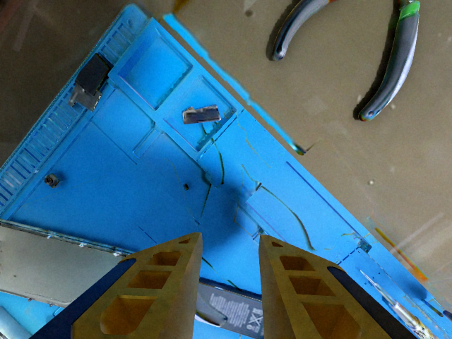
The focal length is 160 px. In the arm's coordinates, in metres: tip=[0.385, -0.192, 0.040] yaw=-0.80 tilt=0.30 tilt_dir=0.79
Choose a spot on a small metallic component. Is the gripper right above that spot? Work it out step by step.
Small metallic component: pixel (213, 113)
Going straight down, the gripper lands at: (231, 214)
Error right in the image ≈ -0.015 m
Error up in the image ≈ 0.074 m
Image right, in the arm's axes = (cos(yaw), sin(yaw)) = (cos(-0.80), sin(-0.80)) = (0.697, -0.717)
Image up, in the arm's axes = (-sin(yaw), cos(yaw)) = (0.717, 0.697)
Move = error right * image right + error up * image up = -0.015 * (0.697, -0.717) + 0.074 * (0.717, 0.697) = (0.043, 0.062) m
New position = tip + move = (0.385, -0.192) + (0.043, 0.062) = (0.428, -0.130) m
Distance to move = sqrt(0.043^2 + 0.062^2) = 0.075 m
Lined up (within 0.02 m)? 0.075 >= 0.02, so no
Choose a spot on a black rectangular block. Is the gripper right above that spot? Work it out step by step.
Black rectangular block: pixel (91, 94)
Going straight down, the gripper lands at: (231, 214)
Error right in the image ≈ -0.102 m
Error up in the image ≈ 0.086 m
Image right, in the arm's axes = (cos(yaw), sin(yaw)) = (cos(-0.80), sin(-0.80)) = (0.697, -0.717)
Image up, in the arm's axes = (-sin(yaw), cos(yaw)) = (0.717, 0.697)
Move = error right * image right + error up * image up = -0.102 * (0.697, -0.717) + 0.086 * (0.717, 0.697) = (-0.009, 0.133) m
New position = tip + move = (0.385, -0.192) + (-0.009, 0.133) = (0.376, -0.059) m
Distance to move = sqrt((-0.009)^2 + 0.133^2) = 0.133 m
Lined up (within 0.02 m)? 0.133 >= 0.02, so no
